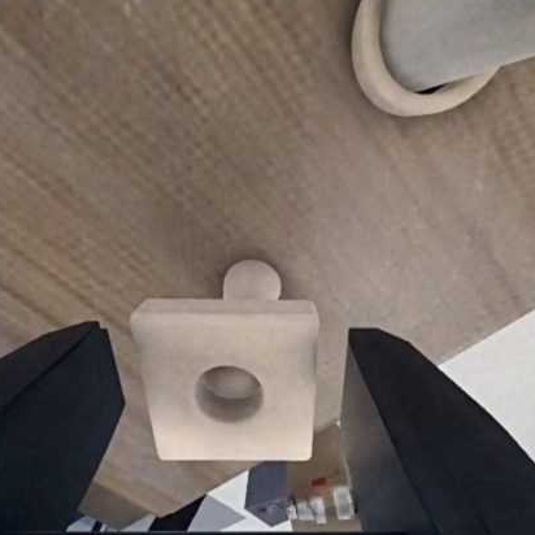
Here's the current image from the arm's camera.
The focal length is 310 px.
* **the light wooden ring left-right relation to gripper:** right
* **Camera frame vertical offset sign from the gripper's centerline for the light wooden ring:** up
* **pixel (x=369, y=305) offset from gripper (L/R):** 5cm right
* **the light wooden ring offset from the gripper tips along pointing direction:** 4cm
